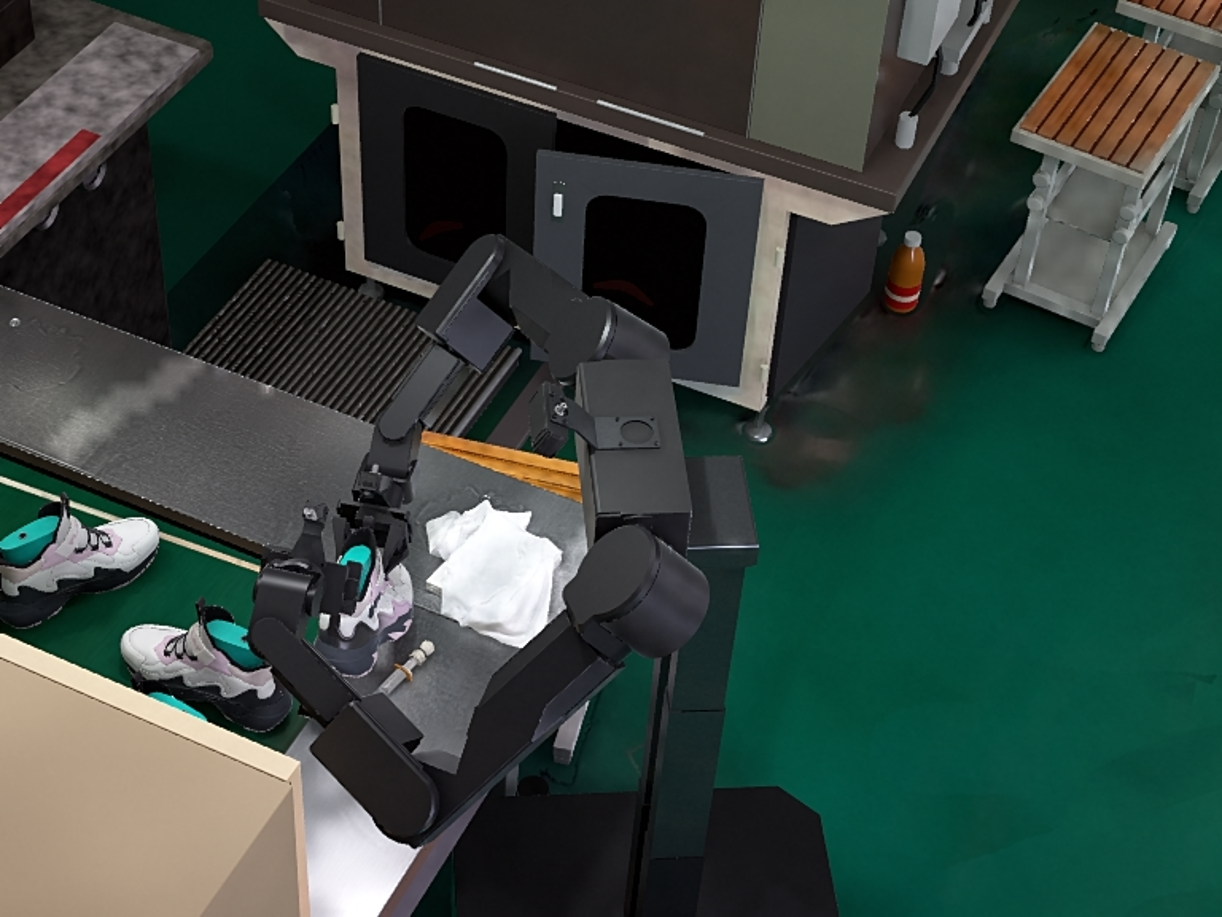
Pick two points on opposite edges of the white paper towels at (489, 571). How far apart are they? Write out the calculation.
Actual size ~ 15.6 cm
Edge pixels: (448, 561), (551, 587)
Apparent size = sqrt((551 - 448)**2 + (587 - 561)**2) = 106 px
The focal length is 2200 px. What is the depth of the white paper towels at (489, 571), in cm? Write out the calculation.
Depth = focal length * actual size / apparent size = 2200 * 15.6 / 106 = 323.8 cm
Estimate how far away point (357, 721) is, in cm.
254.9
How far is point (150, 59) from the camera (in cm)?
396.8
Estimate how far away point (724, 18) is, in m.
3.951
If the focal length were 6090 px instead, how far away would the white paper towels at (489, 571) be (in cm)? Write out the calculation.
Depth = focal length * actual size / apparent size = 6090 * 15.6 / 106 = 896.3 cm
